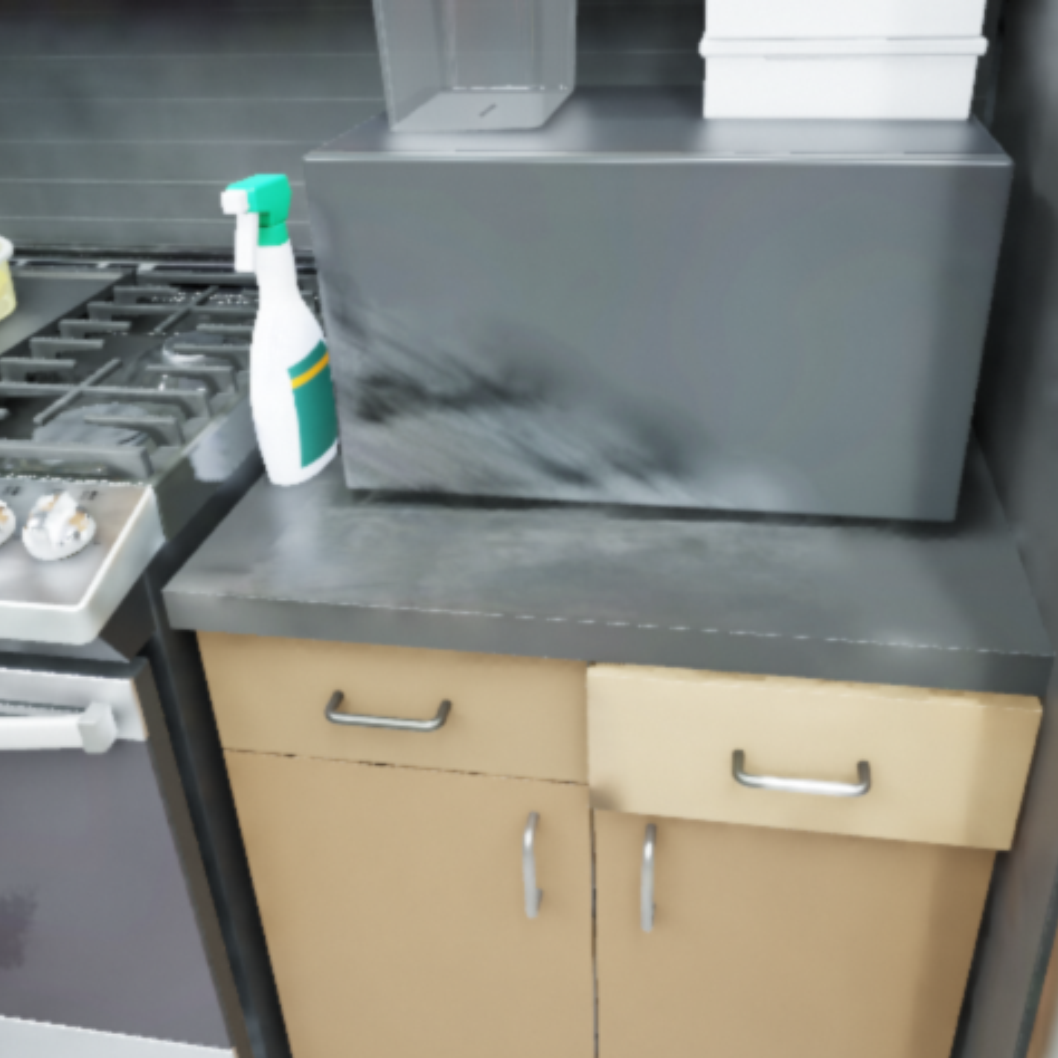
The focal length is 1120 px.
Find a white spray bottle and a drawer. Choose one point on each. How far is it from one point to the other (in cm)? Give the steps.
White spray bottle: pixel (302, 429), depth ≈ 106.6 cm
Drawer: pixel (672, 719), depth ≈ 89.3 cm
Gap across the image ≈ 41.5 cm
Depth gap = 106.6 − 89.3 = 17.3 cm
Distance = √(gap across the image² + depth gap²) = √(41.5² + 17.3²) = 45.0 cm
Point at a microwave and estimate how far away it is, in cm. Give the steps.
Pixel: (561, 295)
Edges: (317, 275), (988, 313)
Size in pixels = √((988 − 317)² + (313 − 275)²) = 672 px
Physical size ≈ 53.9 cm
Distance from the camera = focal length × physical size ÷ size in pixels = 1120 × 53.9 ÷ 672 = 89.8 cm
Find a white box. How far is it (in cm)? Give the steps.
Pixel: (940, 74)
Edges: (705, 76), (972, 79)
Size in pixels = √((972 − 705)² + (79 − 76)²) = 267 px
Physical size ≈ 21.9 cm
Distance from the camera = focal length × physical size ÷ size in pixels = 1120 × 21.9 ÷ 267 = 91.9 cm
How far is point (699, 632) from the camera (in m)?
0.857
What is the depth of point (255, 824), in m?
1.082
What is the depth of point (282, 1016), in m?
1.277
